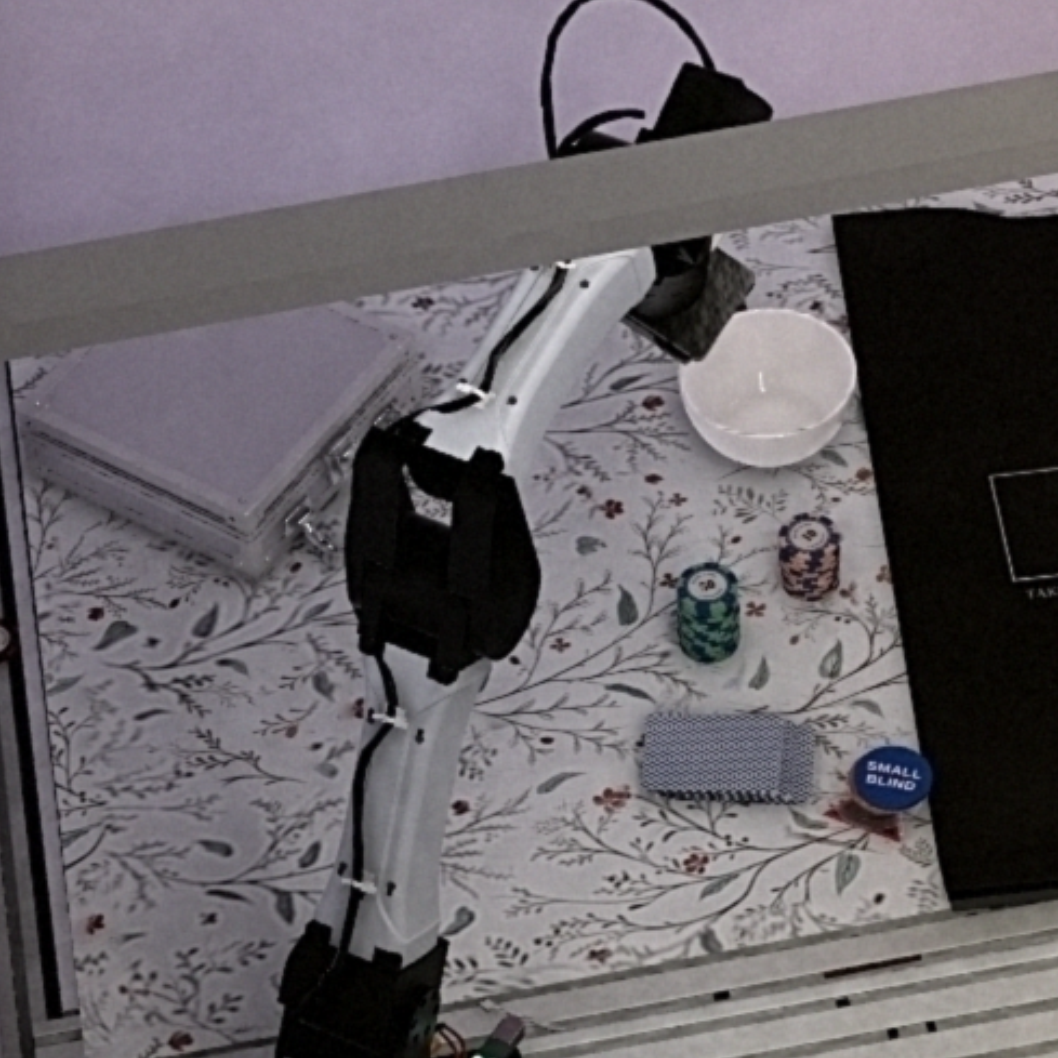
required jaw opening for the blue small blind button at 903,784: 5 centimetres
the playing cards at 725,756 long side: 9 centimetres
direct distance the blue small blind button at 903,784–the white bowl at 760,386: 39 centimetres
